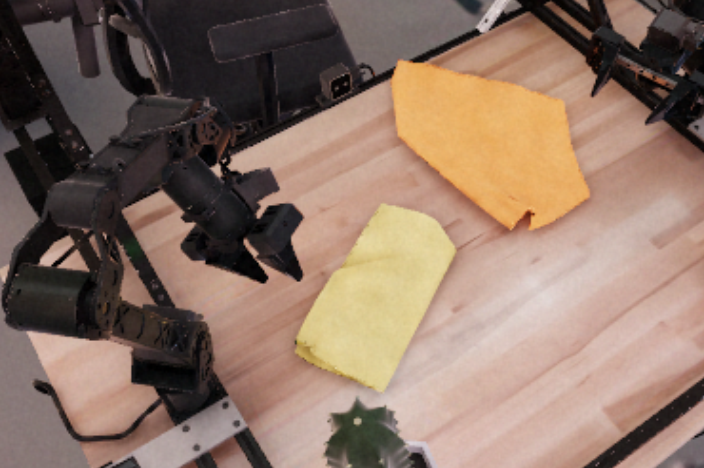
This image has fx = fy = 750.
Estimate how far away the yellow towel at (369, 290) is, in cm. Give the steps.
True size ~ 14.1 cm
Endpoints: (335, 272), (422, 317)
Size in pixels = sqrt((422 - 335)**2 + (317 - 272)**2) = 98 px
Distance = focal length * true size / size in pixels = 750 * 14.1 / 98 = 107.9 cm
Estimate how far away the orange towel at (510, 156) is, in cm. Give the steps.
True size ~ 32.5 cm
Endpoints: (396, 118), (585, 181)
Size in pixels = sqrt((585 - 396)**2 + (181 - 118)**2) = 199 px
Distance = focal length * true size / size in pixels = 750 * 32.5 / 199 = 122.5 cm
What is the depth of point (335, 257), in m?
1.110
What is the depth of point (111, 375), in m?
1.005
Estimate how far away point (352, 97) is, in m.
1.297
